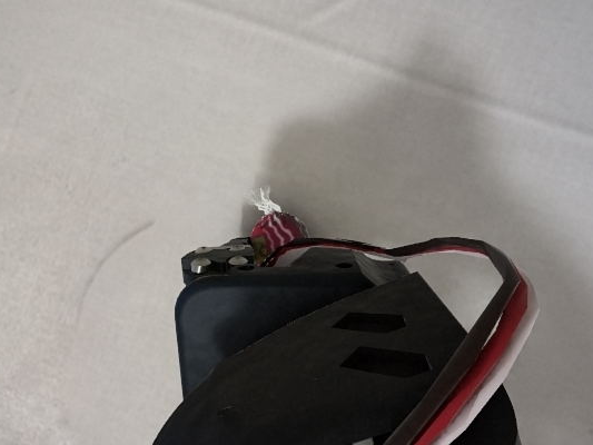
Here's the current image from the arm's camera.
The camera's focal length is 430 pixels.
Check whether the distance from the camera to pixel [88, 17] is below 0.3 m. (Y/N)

Y

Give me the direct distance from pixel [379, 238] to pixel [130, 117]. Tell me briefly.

Straight-line distance, pixel [379, 238] to pixel [130, 117]: 13.8 cm.

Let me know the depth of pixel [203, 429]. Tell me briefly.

Pixel [203, 429] has a depth from the camera of 7.5 cm.

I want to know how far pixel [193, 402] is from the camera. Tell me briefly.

The camera sees pixel [193, 402] at a depth of 8.4 cm.

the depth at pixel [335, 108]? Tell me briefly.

Pixel [335, 108] lies at roughly 21.0 cm from the camera.

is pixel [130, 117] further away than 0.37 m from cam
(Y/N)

N

